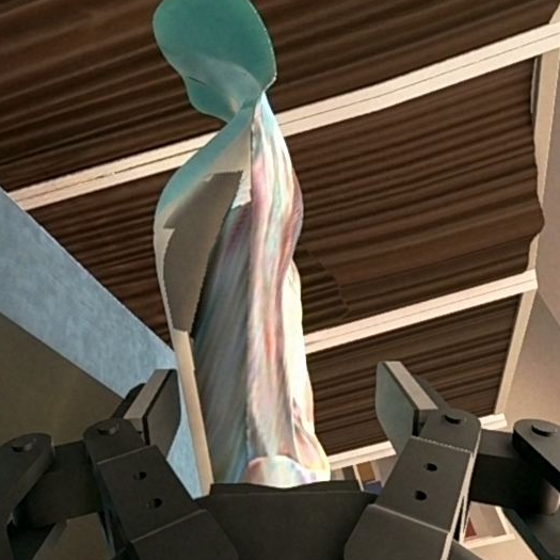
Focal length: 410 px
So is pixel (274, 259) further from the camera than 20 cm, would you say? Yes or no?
No
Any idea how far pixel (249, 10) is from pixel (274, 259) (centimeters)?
Around 6.0 cm
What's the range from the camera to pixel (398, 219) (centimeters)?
Around 81.9 cm
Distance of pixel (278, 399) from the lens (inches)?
Around 5.2 in
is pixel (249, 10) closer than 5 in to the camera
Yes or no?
Yes
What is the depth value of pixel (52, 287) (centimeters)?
Around 39.9 cm
